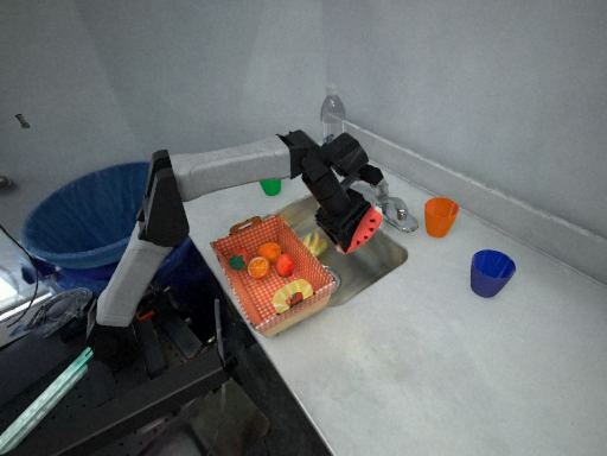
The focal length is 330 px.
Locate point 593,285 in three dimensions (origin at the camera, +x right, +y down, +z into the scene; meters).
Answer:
(0.597, 0.118, 0.688)

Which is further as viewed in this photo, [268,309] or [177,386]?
[268,309]

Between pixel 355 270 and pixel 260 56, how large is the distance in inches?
31.21

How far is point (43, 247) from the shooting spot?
3.693 feet

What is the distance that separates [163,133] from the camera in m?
1.437

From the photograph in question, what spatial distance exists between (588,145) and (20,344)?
129.5 centimetres

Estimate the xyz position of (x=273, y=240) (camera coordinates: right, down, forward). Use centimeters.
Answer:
(-7.6, 3.1, 83.7)

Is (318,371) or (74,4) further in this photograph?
(74,4)

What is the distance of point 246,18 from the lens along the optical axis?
108.0 centimetres

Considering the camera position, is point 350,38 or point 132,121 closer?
point 350,38

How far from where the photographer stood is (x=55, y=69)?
121.1 centimetres

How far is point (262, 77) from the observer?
3.938 feet

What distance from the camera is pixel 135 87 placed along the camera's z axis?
4.309ft

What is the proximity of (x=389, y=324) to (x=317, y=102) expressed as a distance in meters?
0.865

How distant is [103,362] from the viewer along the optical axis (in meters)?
0.656

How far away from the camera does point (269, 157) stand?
20.94 inches

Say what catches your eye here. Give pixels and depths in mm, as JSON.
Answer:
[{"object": "red checkered basket", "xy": [266, 299], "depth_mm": 742}, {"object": "silver sink tap", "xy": [400, 207], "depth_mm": 709}, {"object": "plush orange", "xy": [261, 271], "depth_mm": 764}, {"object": "orange cup", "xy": [446, 208], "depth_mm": 835}, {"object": "blue cup", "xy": [496, 267], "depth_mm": 700}, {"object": "red toy fruit", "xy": [282, 268], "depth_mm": 764}]

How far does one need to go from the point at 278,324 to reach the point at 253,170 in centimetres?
29.6
